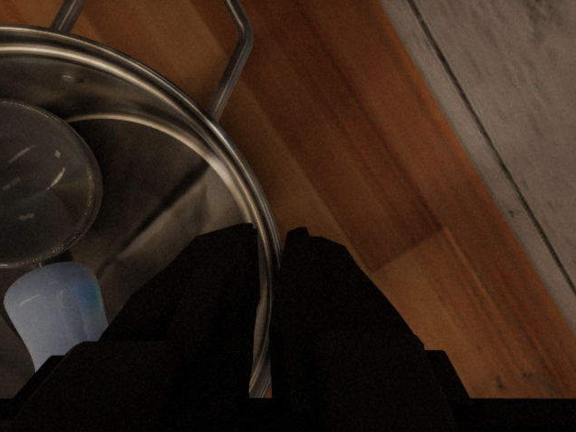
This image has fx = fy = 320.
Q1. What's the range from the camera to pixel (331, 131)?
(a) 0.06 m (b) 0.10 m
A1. (b) 0.10 m

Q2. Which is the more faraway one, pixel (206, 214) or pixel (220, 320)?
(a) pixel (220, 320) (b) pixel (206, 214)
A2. (b) pixel (206, 214)

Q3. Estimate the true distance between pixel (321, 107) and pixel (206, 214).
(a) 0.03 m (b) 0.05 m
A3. (b) 0.05 m

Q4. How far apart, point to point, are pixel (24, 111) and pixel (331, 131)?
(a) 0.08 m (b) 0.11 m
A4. (a) 0.08 m

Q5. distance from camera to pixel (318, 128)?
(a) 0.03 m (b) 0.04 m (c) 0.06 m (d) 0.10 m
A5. (d) 0.10 m

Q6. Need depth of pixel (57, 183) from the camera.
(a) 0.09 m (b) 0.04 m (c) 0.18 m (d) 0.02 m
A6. (a) 0.09 m

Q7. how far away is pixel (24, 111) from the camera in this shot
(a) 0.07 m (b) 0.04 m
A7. (a) 0.07 m

